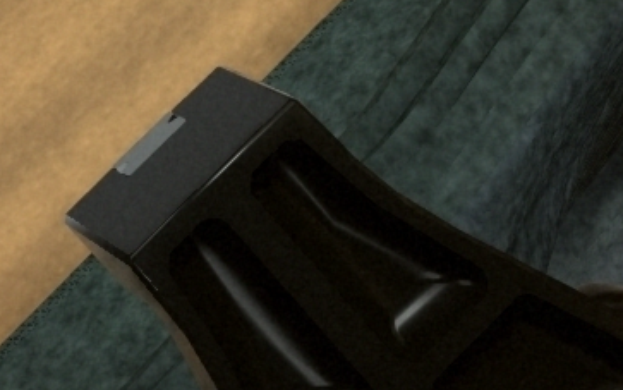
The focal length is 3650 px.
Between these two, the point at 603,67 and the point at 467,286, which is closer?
the point at 467,286

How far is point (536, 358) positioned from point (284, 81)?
0.153 m

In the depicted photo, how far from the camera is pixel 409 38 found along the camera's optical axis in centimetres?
46.6

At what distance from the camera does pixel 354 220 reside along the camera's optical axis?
31.3 cm

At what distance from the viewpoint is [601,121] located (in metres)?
0.432

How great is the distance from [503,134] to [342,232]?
0.340 feet

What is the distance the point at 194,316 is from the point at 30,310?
0.602ft

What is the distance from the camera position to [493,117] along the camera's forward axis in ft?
1.362

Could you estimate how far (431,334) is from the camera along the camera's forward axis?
1.034 ft

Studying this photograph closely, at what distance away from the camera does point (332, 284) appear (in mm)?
312

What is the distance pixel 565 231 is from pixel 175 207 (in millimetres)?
178

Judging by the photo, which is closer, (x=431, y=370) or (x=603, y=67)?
(x=431, y=370)

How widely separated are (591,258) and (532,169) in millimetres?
62

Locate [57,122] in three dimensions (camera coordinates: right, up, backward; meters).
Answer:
(-0.034, 0.010, -0.492)

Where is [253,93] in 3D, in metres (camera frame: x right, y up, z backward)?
(-0.005, 0.009, -0.311)

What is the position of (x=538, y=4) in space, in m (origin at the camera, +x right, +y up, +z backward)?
(0.026, 0.022, -0.419)

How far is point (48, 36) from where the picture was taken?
19.47 inches

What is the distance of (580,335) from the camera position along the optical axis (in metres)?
0.323

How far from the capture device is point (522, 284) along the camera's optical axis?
0.315 m
